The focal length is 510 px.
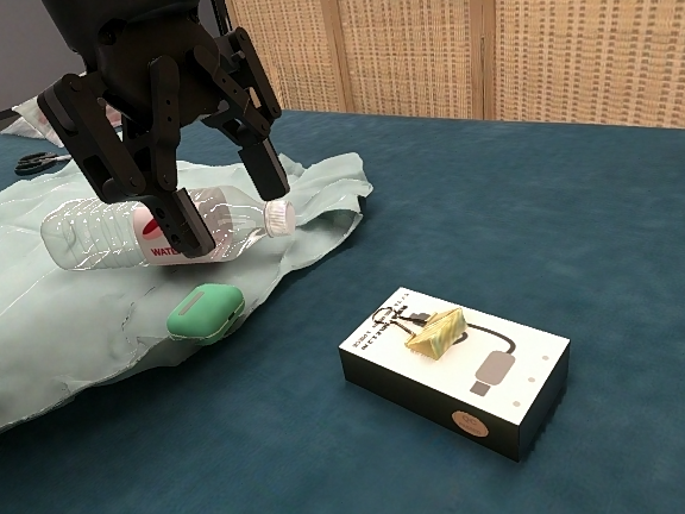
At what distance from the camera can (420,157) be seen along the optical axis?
0.60 m

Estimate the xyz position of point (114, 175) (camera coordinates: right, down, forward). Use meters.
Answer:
(-0.106, -0.038, 0.239)

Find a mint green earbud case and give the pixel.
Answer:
(198,307)

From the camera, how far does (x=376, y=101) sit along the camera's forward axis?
144.1 centimetres

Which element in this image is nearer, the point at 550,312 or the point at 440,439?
the point at 440,439

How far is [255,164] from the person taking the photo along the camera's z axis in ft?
1.09

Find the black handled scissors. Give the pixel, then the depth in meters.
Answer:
[25, 167], 0.829 meters

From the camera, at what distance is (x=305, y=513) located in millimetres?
248

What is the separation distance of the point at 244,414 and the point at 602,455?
194 mm

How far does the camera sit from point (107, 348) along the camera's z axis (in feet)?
1.26

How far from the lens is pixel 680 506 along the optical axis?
222 millimetres

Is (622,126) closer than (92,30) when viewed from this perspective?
No

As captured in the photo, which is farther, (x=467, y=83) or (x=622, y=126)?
(x=467, y=83)

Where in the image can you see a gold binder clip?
(454,323)

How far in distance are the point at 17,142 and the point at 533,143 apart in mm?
981

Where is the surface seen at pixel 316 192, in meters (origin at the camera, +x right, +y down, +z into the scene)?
(-0.027, -0.068, 0.537)

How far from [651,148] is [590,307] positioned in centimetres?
27.7

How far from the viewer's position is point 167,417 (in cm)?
31.8

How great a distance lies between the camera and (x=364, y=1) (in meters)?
1.31

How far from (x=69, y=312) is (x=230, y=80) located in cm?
24.7
